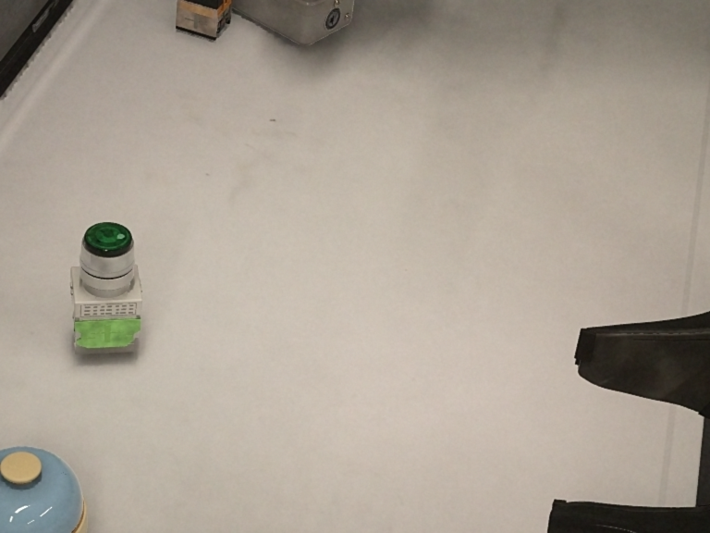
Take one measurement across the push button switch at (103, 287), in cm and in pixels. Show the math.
Real size ≈ 3.6 cm
Opposite edges: (71, 289), (141, 285)
Apparent size = √((141 - 71)² + (289 - 285)²) = 70 px
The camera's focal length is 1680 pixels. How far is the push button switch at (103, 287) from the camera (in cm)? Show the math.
Distance = focal length · real size / apparent size = 1680 · 3.6 / 70 = 86.4 cm
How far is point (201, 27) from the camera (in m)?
1.142
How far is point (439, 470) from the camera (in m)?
0.859
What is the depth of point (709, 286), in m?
1.001
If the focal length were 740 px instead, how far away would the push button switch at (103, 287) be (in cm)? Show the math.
Distance = focal length · real size / apparent size = 740 · 3.6 / 70 = 38.1 cm
